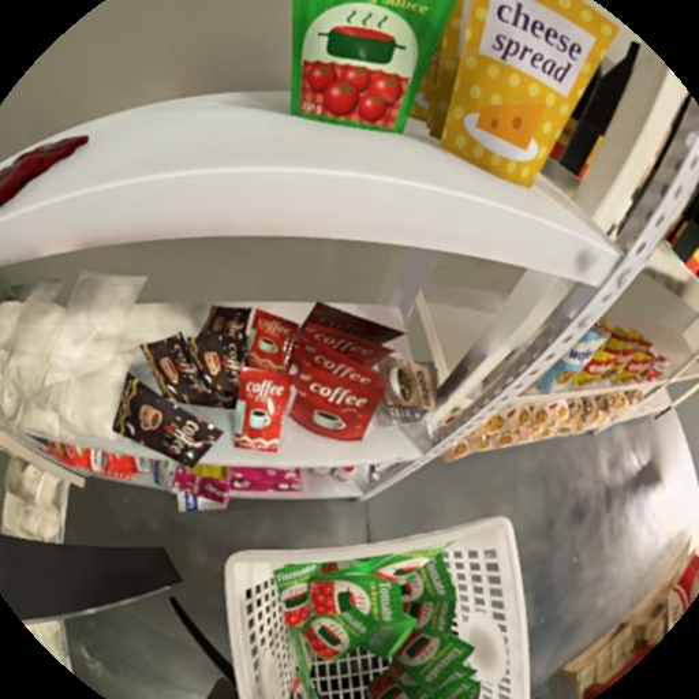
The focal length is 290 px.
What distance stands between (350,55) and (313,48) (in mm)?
27

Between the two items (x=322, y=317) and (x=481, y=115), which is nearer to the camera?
(x=481, y=115)

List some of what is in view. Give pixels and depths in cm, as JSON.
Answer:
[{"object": "red coffee pouches", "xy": [340, 336], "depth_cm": 42.3}, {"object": "dark brown coffee sachets", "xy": [178, 374], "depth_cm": 42.4}, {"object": "translucent white packets", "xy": [77, 385], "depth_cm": 37.4}, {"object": "green tomato sauce pouch", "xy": [303, 664], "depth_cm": 25.9}, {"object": "yellow pouch", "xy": [522, 88], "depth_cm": 10.5}, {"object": "white plastic basket", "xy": [239, 578], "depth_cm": 23.9}]

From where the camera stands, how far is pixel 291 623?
1.174ft

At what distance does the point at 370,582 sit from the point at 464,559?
0.510 feet

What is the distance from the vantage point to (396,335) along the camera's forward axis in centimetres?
39.0

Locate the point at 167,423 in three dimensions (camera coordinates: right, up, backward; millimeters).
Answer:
(-288, -118, -393)

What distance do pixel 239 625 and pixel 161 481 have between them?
61.4 cm

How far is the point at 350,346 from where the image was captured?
1.412ft

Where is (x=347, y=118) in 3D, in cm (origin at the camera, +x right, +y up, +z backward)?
(-0.1, 15.9, -15.8)

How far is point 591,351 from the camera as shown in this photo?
526mm

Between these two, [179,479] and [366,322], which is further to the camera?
[179,479]

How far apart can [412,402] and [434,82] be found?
41.5cm

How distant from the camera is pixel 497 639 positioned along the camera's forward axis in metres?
0.231

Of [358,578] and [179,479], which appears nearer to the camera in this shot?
[358,578]

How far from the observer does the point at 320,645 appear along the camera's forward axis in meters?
0.329

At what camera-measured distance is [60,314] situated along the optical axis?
0.377 m

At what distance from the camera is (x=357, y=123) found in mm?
161
